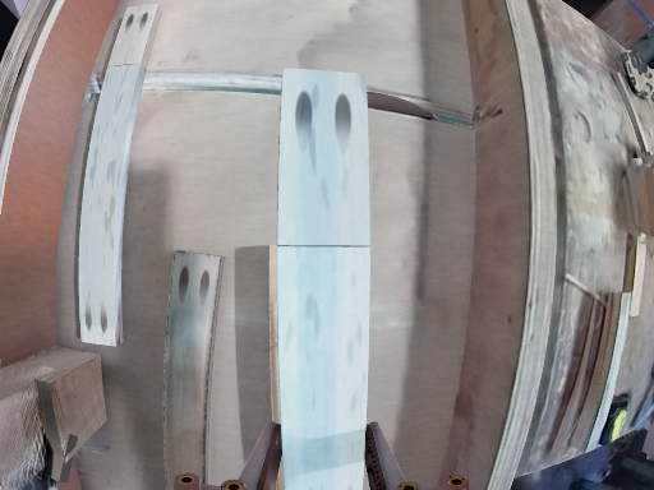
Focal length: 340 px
Prompt: What distance separates the pale blue offcut near 326,183 from the pale blue wooden strip near 314,331?
Response: Around 68 mm, point to point.

Prompt: Taking the pale blue wooden strip near 314,331 as the closer one, how much farther is the surface at 143,249?
Response: 158 mm behind.

Prompt: Based on this photo, what's the distance between the surface at 79,24 and the surface at 128,313?
Response: About 323 mm apart.

Prompt: How far off is the pale blue offcut near 326,183 from whoever took this picture?
Response: Approximately 155 mm.

Prompt: Tell me how far into the scene the surface at 56,415 sits, measured from the camera.
Response: Somewhere near 198 mm.

Prompt: Check whether the distance from the camera to the surface at 397,262 is below 200 mm. Write 1 for yes and 0 for no.
Response: 0

Prompt: The surface at 79,24: less than 500 mm from camera? Write 1 for yes and 0 for no.
Response: 1

Prompt: Let me know whether the surface at 146,170 is farther from the camera than 130 mm. Write 1 for yes and 0 for no.
Response: 1

